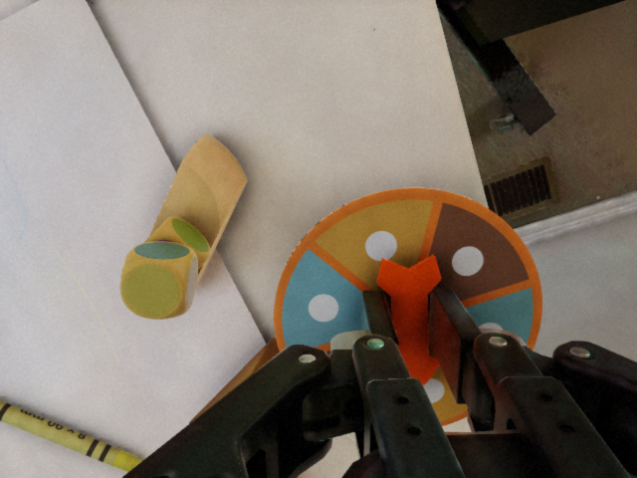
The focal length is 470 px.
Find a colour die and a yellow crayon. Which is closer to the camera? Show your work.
Colour die: pixel (144, 278), depth ≈ 14.1 cm
Yellow crayon: pixel (122, 463), depth ≈ 23.0 cm
Depths: 14.1 < 23.0
Closer to the camera: colour die
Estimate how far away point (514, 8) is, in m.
0.807
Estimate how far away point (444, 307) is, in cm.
15.0
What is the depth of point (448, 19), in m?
1.068
